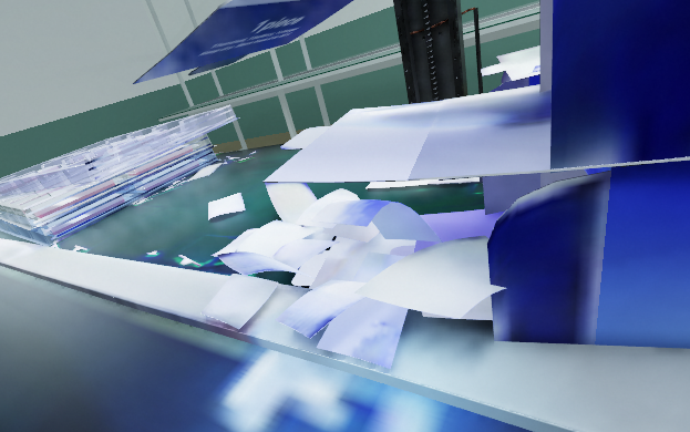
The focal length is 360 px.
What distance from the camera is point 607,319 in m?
0.14

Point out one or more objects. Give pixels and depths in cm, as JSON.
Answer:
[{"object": "tray", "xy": [134, 148], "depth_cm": 50.3}, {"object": "paper slip", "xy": [305, 311], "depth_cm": 17.2}]

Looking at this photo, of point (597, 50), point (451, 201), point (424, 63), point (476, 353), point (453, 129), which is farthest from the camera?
point (424, 63)

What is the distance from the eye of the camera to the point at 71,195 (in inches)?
18.81

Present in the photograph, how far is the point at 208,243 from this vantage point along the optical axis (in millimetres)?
327

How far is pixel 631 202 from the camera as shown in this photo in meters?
0.12

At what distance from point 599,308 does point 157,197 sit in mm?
561

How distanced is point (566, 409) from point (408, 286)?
0.208 feet

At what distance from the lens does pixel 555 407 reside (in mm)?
122

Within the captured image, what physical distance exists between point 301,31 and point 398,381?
20.2 cm

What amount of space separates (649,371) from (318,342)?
123mm

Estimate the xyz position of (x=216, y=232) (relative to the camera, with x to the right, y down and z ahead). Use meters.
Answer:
(-0.130, 0.018, 0.348)

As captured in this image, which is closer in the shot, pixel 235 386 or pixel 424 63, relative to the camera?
pixel 235 386

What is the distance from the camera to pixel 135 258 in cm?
33.7

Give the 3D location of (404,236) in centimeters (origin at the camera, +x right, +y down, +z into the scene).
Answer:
(3.3, 1.4, 21.8)

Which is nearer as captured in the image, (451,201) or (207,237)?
(451,201)

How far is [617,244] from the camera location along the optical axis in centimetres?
12.2

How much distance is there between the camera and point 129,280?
0.943ft
